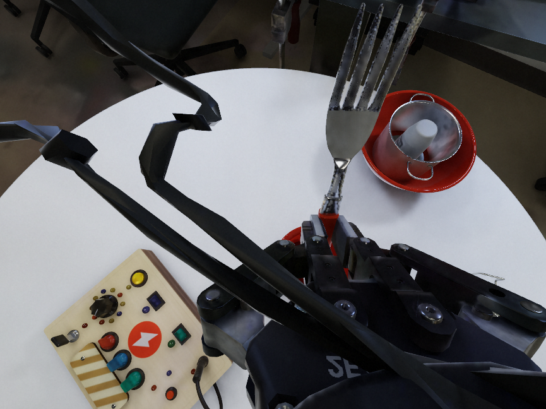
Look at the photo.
- farther one between the silver pot at 444,123 and the wooden switch board toy at 131,373: the silver pot
- sensor-to-spot at 90,261 distance: 33.9 cm
- the spot at 93,379 vs the fork at 348,139 nearer: the fork at 348,139
- farther one between the spot at 447,269 and the spot at 322,191: the spot at 322,191
